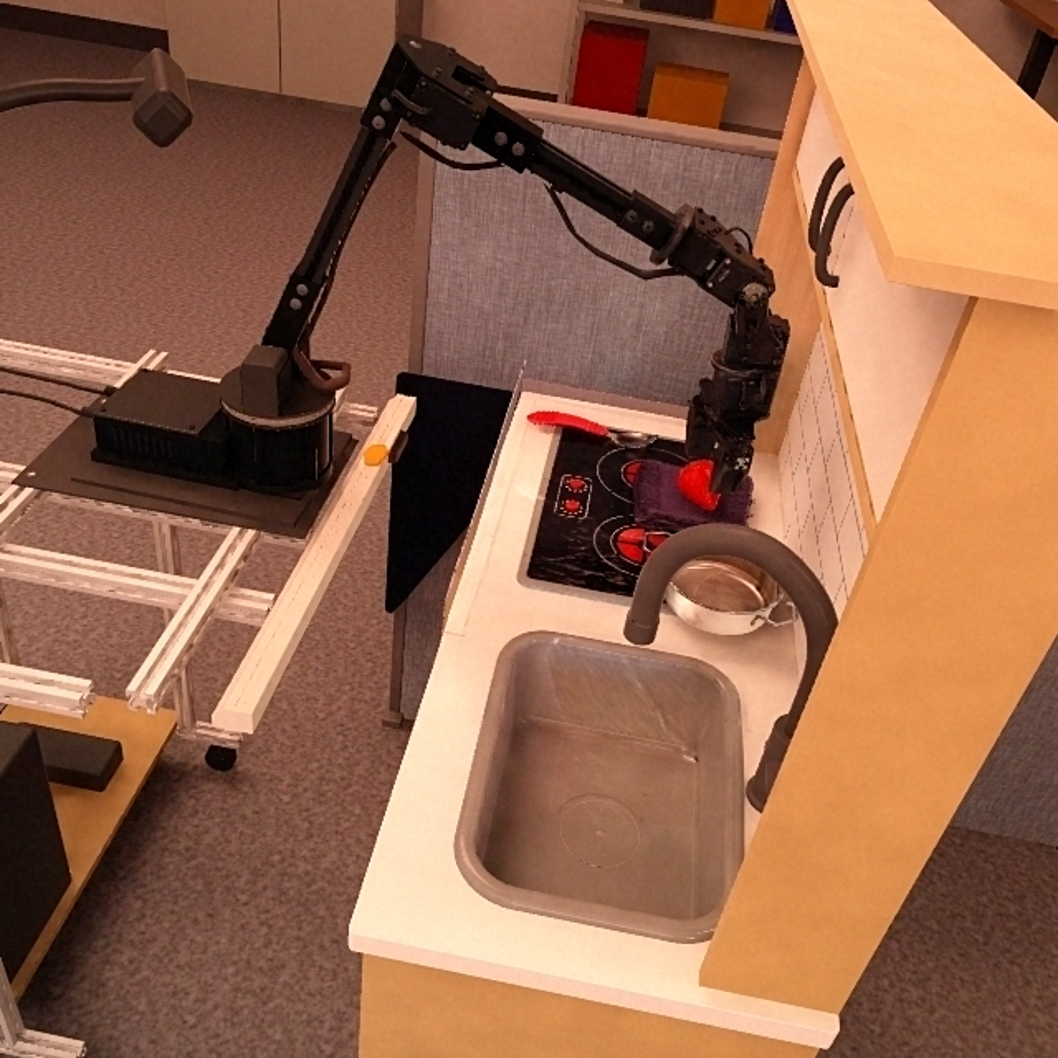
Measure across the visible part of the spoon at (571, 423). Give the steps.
Real size: about 12.7 cm
Opposite edges: (529, 413), (649, 443)
Size in pixels = sqrt((649 - 529)^2 + (443 - 413)^2) = 124 px
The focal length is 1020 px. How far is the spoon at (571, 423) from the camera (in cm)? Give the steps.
Depth = focal length * real size / size in pixels = 1020 * 12.7 / 124 = 104.5 cm
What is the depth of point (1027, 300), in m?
0.321
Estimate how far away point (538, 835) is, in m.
0.727
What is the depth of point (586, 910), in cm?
60.4
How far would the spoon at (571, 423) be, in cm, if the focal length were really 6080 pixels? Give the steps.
Depth = focal length * real size / size in pixels = 6080 * 12.7 / 124 = 622.7 cm
